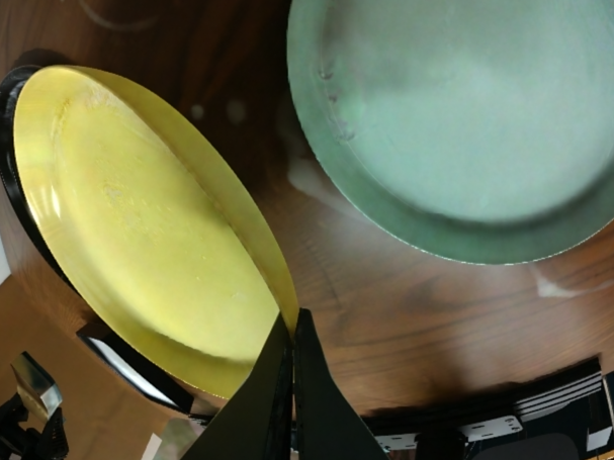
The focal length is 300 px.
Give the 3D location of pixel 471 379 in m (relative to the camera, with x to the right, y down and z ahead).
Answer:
(0.169, 0.154, 0.252)

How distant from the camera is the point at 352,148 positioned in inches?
5.73

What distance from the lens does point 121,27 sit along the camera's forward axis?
0.143 m

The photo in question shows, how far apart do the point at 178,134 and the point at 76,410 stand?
3.881 feet

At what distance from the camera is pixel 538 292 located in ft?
0.562

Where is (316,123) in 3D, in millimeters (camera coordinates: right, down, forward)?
(4, -49, 133)

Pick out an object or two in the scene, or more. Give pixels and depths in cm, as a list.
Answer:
- rectangular tray (140,365): 46.5 cm
- yellow plate (98,189): 11.6 cm
- tan sponge (39,386): 21.5 cm

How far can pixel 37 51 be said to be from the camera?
0.544 ft

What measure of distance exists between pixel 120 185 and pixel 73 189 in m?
0.056

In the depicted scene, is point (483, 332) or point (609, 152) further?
point (483, 332)

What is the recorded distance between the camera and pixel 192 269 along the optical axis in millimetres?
117

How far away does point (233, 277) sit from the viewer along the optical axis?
0.355ft

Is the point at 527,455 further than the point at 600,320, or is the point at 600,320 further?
the point at 527,455

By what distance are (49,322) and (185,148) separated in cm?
118.3

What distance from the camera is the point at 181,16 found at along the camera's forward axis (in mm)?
133

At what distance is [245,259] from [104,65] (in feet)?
0.634

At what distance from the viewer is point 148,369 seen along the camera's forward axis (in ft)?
1.570

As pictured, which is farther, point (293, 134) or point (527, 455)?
point (527, 455)
